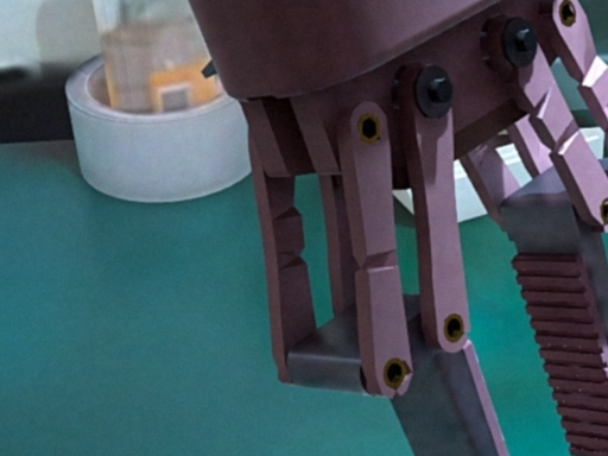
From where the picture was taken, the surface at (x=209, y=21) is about 25.6 centimetres away.
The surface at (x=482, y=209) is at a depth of 68.1 centimetres.
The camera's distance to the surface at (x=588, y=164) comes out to 29.7 centimetres.
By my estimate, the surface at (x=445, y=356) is 27.4 centimetres from the camera.
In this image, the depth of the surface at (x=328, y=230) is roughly 28.7 centimetres.
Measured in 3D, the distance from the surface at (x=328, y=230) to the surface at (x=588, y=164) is 6.1 centimetres.
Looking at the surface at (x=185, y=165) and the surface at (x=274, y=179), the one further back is the surface at (x=185, y=165).
